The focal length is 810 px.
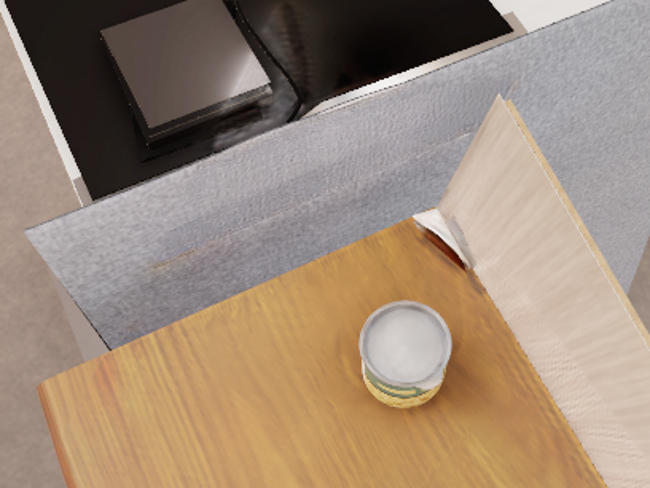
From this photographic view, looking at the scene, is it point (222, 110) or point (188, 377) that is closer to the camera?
point (188, 377)

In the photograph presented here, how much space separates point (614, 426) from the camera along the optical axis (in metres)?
0.520

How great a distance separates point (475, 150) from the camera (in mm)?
555

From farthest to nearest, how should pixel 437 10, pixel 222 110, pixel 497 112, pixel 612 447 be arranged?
pixel 437 10 > pixel 222 110 > pixel 612 447 > pixel 497 112

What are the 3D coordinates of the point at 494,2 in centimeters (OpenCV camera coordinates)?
(16.6, -23.7, 78.7)

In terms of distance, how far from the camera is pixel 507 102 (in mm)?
482

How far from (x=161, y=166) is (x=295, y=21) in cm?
19.4

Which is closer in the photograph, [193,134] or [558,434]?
[558,434]

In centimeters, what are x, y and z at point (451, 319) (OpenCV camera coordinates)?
(10.2, 6.1, 64.8)

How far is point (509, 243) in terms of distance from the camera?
56.7 centimetres

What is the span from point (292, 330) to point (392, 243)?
11.3cm

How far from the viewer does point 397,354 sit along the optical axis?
0.585 meters

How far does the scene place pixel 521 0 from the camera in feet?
2.580

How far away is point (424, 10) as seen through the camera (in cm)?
78.2

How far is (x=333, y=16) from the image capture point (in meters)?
0.783

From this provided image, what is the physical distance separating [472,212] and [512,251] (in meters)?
0.058

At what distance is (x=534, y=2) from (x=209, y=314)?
1.428 ft
